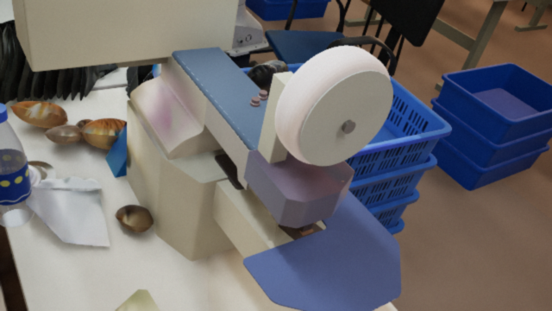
Input: For this image, determine the depth of the white crumpled tissue at column 84, row 212.
Output: It's roughly 848mm from the lens.
Input: How far is pixel column 385, row 73 from where the picture was taken?
Output: It's roughly 527mm from the lens.
Input: Find the depth of pixel column 143, row 214.
Output: Looks like 850mm.
Input: What's the as-the-crow-flies distance from pixel column 143, row 214 to the white crumpled tissue at column 84, row 212?
Output: The distance is about 104mm.
Input: Is pixel column 396, row 223 nearer to the camera than pixel column 185, row 216, or the other way round?
Output: That's pixel column 185, row 216.
Input: Which is closest to the camera between pixel column 195, row 187 and pixel column 378, row 94?
Output: Pixel column 378, row 94 sits closer.
Input: Judging from the image, how far is pixel column 387, row 40 from pixel column 396, row 223?
Output: I get 935mm.
Input: what depth is pixel column 387, row 40 at
Output: Depth: 2156mm.
